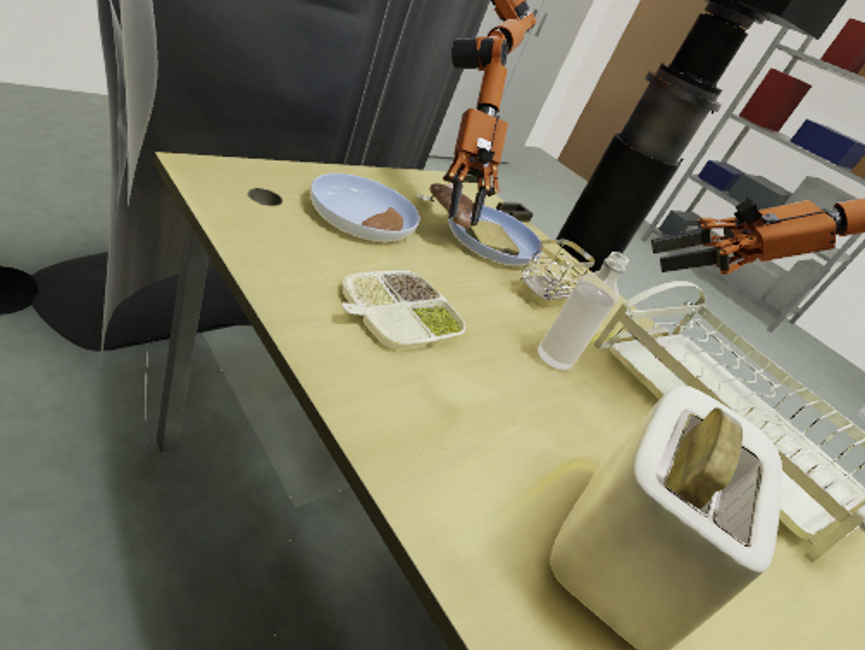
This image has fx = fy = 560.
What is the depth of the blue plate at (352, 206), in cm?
105.0
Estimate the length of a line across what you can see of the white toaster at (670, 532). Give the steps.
Physical size ≈ 26.3 cm
Opposite edges: (598, 617), (759, 429)
Size in the image = √((759 - 598)² + (617 - 429)²) = 248 px
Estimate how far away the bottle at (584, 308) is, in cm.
83.8
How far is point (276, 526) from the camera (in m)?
1.31
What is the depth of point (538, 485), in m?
0.66
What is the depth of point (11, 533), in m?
1.11
